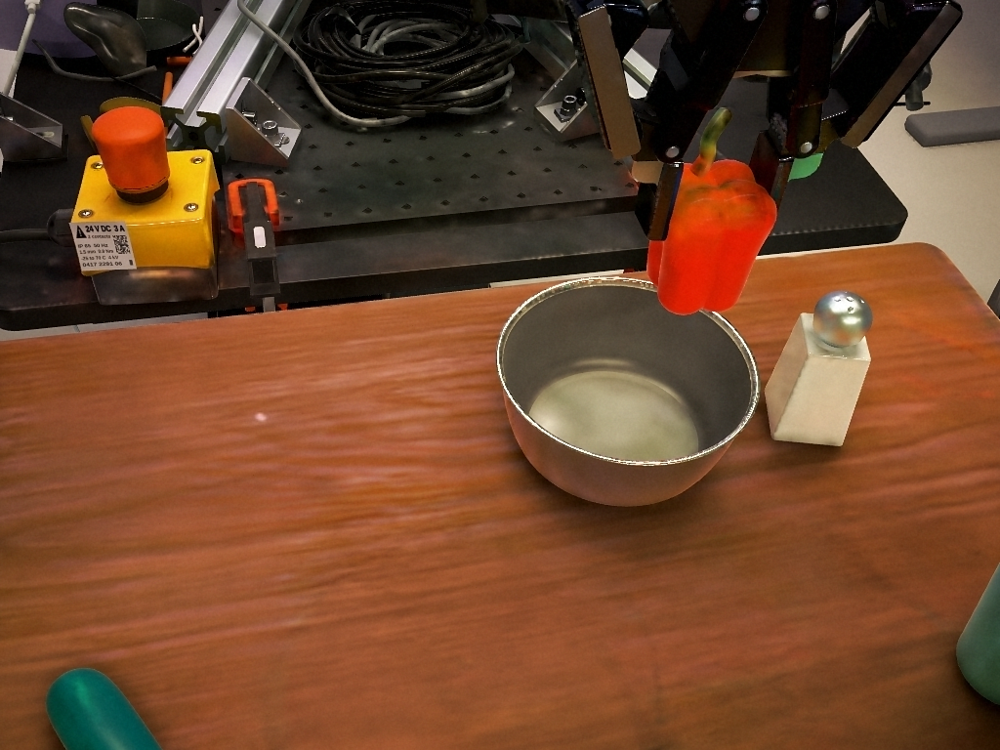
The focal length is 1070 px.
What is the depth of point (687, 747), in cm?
40.8
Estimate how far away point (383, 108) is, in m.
0.750
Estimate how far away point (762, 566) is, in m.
0.469
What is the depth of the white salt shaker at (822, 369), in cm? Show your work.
True size ≈ 4.3 cm
Edges: (781, 355), (863, 383)
Size in pixels = sqrt((863 - 781)^2 + (383 - 355)^2) = 87 px
Distance from the camera = focal length * true size / size in pixels = 1070 * 4.3 / 87 = 52.9 cm
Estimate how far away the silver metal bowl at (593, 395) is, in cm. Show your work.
True size ≈ 11.5 cm
Edges: (499, 335), (731, 443)
Size in pixels = sqrt((731 - 499)^2 + (443 - 335)^2) = 256 px
Distance from the camera = focal length * true size / size in pixels = 1070 * 11.5 / 256 = 48.1 cm
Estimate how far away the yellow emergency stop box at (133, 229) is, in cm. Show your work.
True size ≈ 11.2 cm
Edges: (133, 106), (133, 303)
Size in pixels = 303 - 106 = 197 px
Distance from the camera = focal length * true size / size in pixels = 1070 * 11.2 / 197 = 60.8 cm
